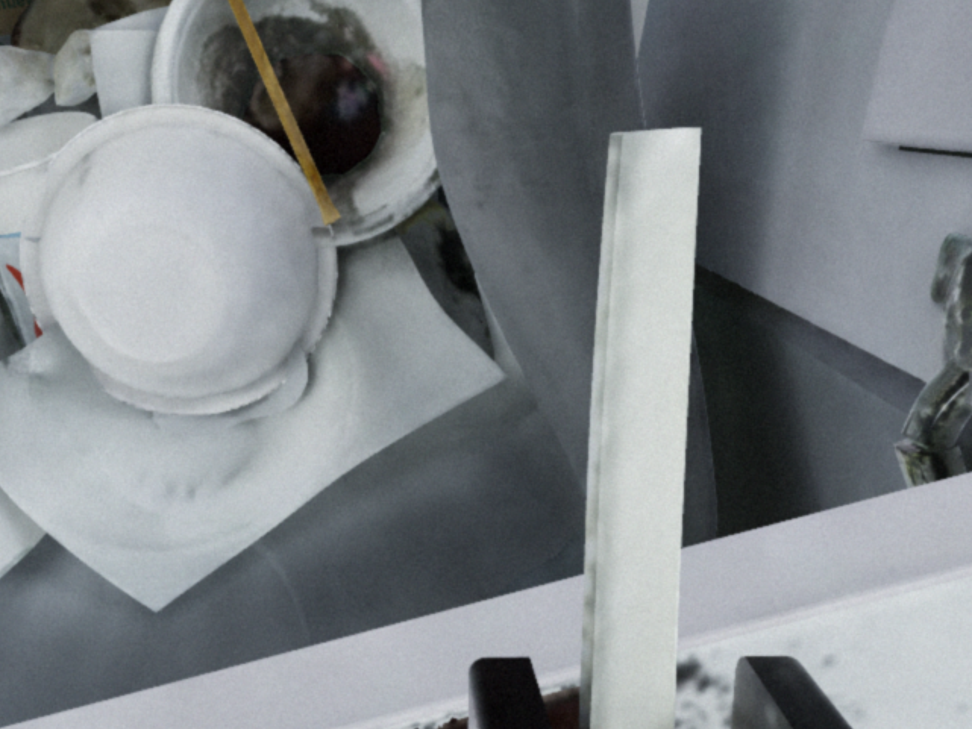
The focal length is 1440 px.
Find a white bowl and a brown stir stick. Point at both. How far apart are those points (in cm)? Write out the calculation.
White bowl: pixel (197, 225), depth ≈ 64.0 cm
Brown stir stick: pixel (250, 38), depth ≈ 68.4 cm
Offset in the image plane ≈ 9.7 cm
Depth offset = 68.4 − 64.0 = 4.4 cm
Total distance = √(offset in the image plane² + depth offset²) = √(9.7² + 4.4²) = 10.7 cm
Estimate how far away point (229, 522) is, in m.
0.684
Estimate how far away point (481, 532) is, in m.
0.673
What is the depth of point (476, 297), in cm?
85.9
